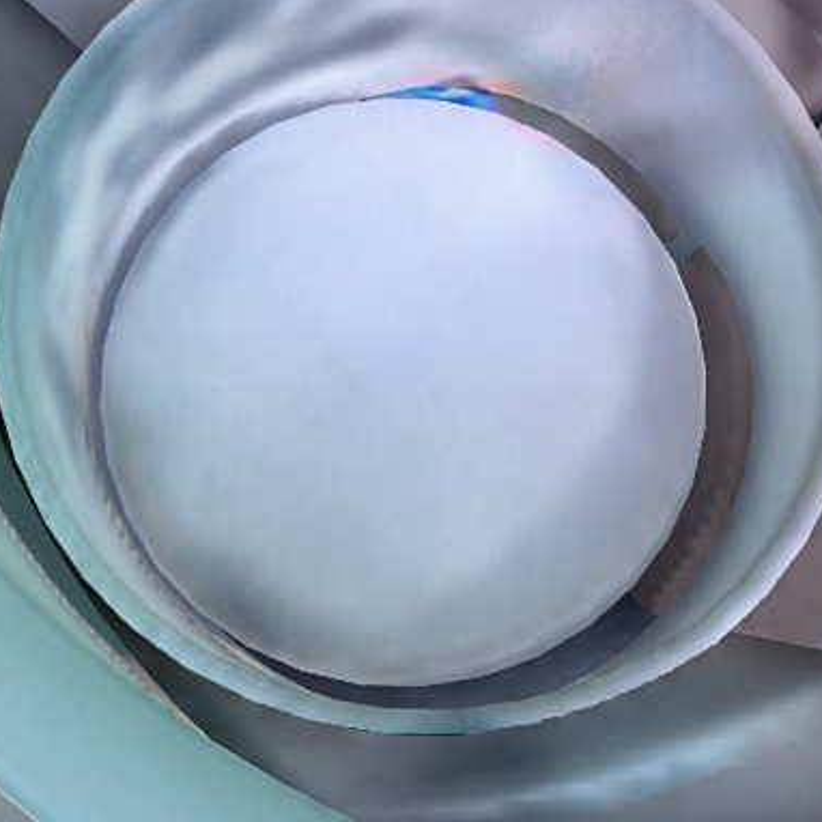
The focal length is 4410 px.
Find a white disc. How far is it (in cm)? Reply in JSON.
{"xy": [446, 433], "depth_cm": 58.4}
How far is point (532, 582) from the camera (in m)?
0.59
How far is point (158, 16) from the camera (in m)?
0.59
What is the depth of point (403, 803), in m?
0.62
